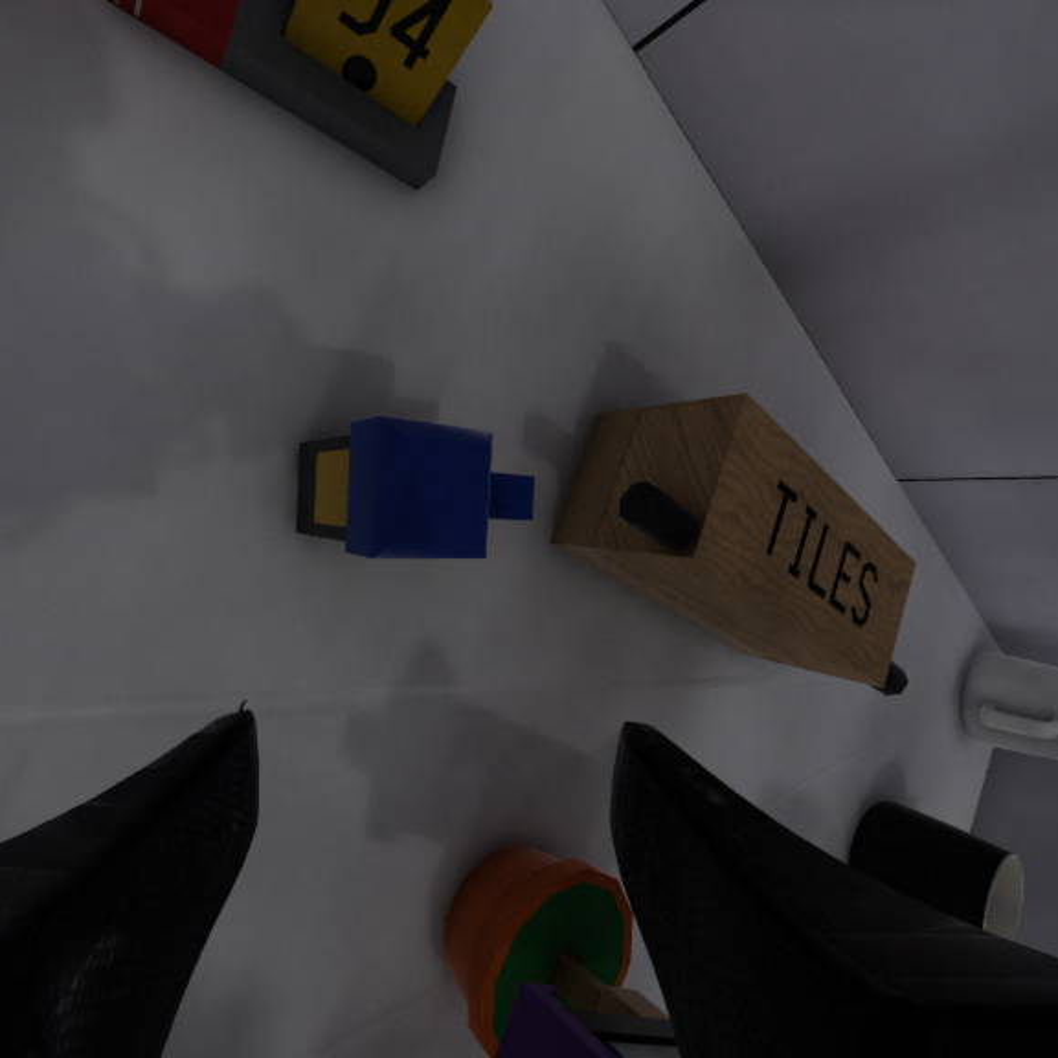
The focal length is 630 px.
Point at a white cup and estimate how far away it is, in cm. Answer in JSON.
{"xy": [1027, 711], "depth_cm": 58.8}
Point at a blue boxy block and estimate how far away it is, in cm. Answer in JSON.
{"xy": [340, 495], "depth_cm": 21.4}
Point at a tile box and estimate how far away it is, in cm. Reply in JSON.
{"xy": [667, 537], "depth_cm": 25.0}
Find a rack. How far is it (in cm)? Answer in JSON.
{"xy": [270, 63], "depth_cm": 22.1}
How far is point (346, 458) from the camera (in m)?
0.21
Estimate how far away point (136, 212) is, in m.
0.22
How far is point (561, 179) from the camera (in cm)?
31.6
